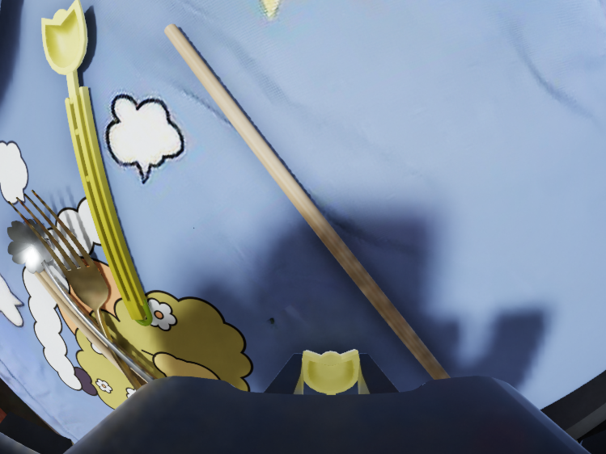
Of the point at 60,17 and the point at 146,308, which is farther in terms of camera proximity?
the point at 146,308

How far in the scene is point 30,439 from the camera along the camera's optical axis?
0.056m

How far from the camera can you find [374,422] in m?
0.024

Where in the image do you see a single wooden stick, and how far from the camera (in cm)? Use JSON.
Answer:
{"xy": [223, 97], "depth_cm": 10.4}

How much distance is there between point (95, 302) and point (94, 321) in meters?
0.015

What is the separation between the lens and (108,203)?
12.2 centimetres

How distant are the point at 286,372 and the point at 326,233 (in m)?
0.054

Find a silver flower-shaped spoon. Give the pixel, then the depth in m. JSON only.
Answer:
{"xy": [35, 258], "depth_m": 0.137}

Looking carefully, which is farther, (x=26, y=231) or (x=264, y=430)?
(x=26, y=231)

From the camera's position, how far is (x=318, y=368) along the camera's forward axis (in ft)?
0.441

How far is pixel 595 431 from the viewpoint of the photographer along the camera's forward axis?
0.187m

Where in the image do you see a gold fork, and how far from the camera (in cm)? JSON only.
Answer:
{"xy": [89, 291], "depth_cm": 14.2}

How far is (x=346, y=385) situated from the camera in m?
0.134

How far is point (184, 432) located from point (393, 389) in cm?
10.0

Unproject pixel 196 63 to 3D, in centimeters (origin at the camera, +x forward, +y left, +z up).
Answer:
(10.0, 3.6, 5.3)

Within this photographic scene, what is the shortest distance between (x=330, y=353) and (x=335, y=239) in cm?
4.5

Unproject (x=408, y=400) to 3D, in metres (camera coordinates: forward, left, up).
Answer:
(0.027, -0.009, -0.016)

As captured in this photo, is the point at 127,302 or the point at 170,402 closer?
the point at 170,402

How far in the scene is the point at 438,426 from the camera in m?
0.022

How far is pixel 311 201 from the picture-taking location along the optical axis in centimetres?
11.7
